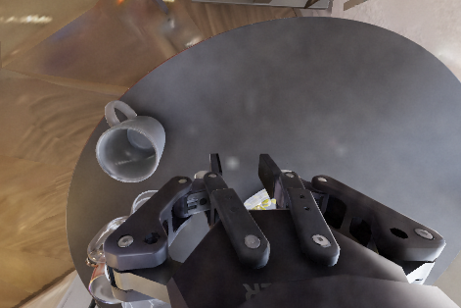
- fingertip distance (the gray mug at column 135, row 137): 28 cm
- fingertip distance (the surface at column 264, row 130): 25 cm
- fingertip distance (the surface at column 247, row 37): 26 cm
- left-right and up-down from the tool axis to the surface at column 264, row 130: 9 cm to the right; 4 cm down
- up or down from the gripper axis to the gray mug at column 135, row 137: down
